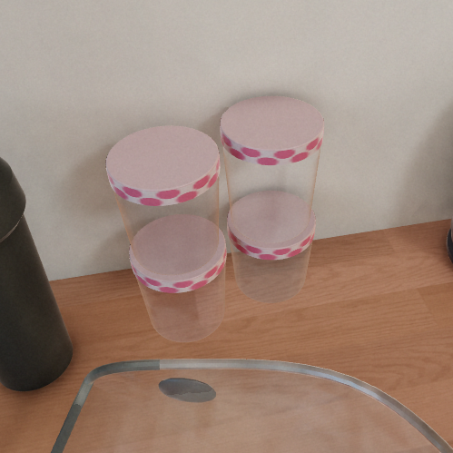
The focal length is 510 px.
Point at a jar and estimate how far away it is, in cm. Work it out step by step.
Pixel: (253, 271)
Edges: (231, 256), (309, 255)
Size in pixels = sqrt((309 - 231)^2 + (256 - 255)^2) = 78 px
True size: about 7.5 cm
Distance from the camera = focal length * true size / size in pixels = 510 * 7.5 / 78 = 49.0 cm
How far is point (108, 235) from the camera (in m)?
0.517
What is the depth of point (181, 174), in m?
0.361
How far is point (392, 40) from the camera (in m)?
0.435
